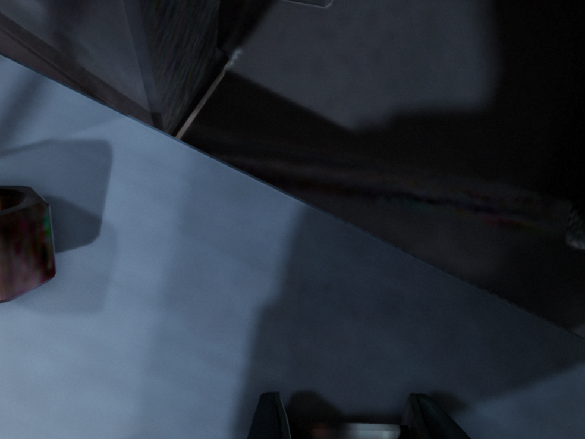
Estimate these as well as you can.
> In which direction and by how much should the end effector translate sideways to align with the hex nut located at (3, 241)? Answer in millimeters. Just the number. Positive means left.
+54
